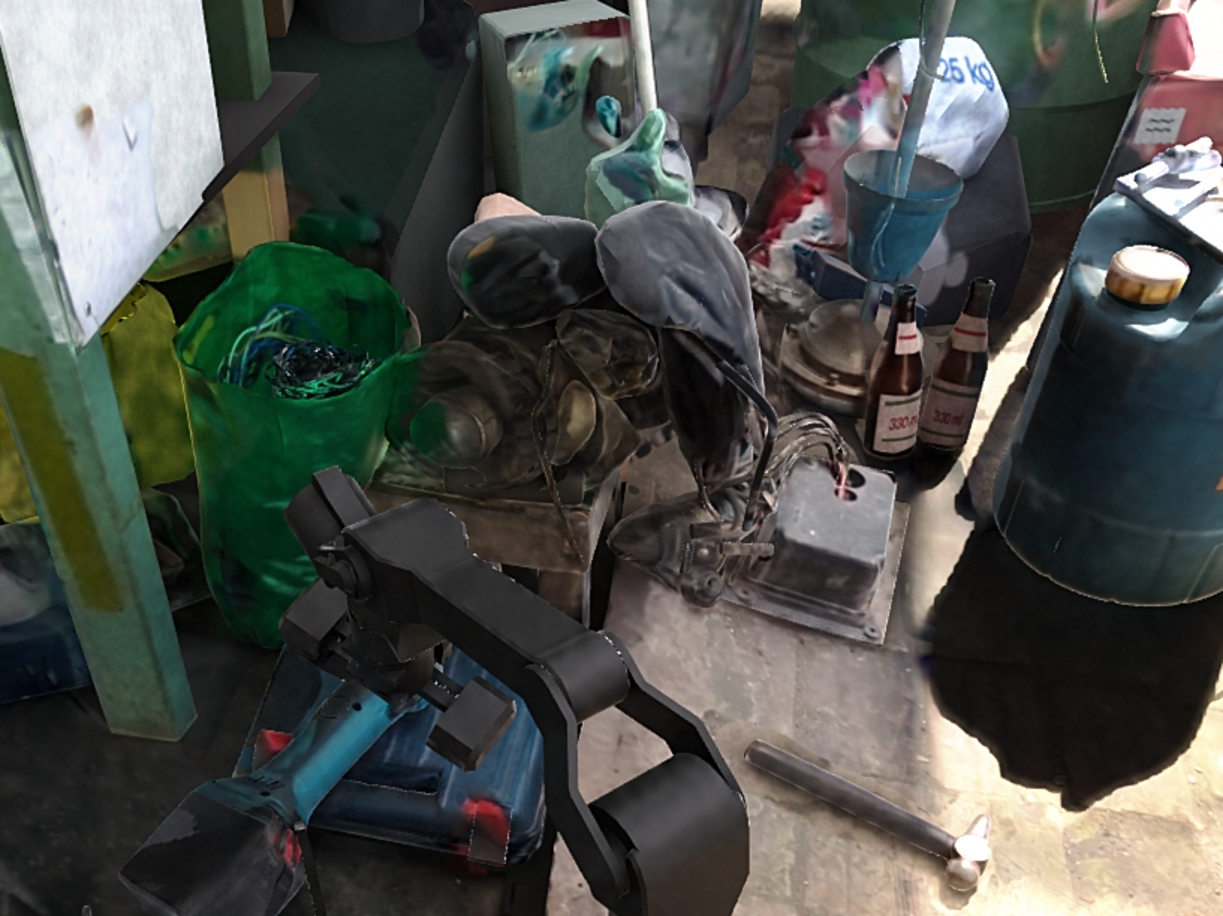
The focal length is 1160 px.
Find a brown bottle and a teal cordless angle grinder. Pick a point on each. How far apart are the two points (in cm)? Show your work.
Brown bottle: pixel (900, 380), depth ≈ 136.8 cm
Teal cordless angle grinder: pixel (235, 859), depth ≈ 92.3 cm
Difference in the image plane ≈ 82.8 cm
Depth difference = 136.8 - 92.3 = 44.5 cm
Straight-line distance = √(difference in the image plane² + depth difference²) = √(82.8² + 44.5²) = 94.0 cm
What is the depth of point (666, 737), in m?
0.607
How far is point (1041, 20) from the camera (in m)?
1.582
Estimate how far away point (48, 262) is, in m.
0.840
